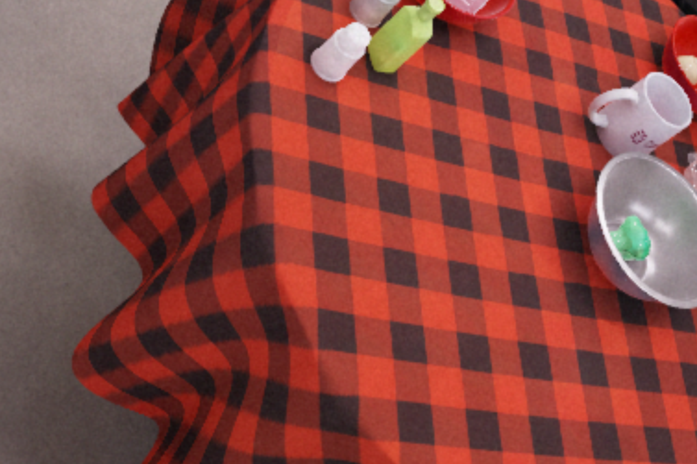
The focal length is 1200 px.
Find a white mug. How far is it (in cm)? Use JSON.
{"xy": [618, 124], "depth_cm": 152.0}
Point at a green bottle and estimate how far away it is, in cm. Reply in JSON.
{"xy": [409, 34], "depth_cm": 131.1}
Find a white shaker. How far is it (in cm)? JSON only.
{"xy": [324, 63], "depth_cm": 129.4}
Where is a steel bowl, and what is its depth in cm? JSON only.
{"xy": [692, 263], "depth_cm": 146.8}
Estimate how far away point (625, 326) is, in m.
1.402
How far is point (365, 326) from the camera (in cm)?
117.8
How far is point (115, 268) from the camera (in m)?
1.849
